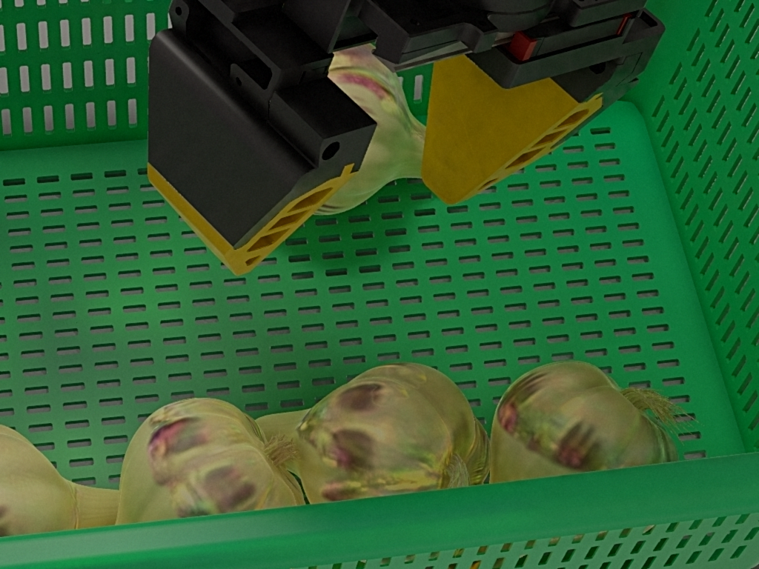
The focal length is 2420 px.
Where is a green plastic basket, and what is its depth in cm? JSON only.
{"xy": [721, 493], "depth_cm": 68.0}
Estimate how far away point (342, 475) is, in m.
0.74
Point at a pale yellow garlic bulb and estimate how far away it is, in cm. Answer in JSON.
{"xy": [543, 413], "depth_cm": 75.0}
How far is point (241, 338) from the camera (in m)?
0.82
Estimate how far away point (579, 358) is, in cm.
83.0
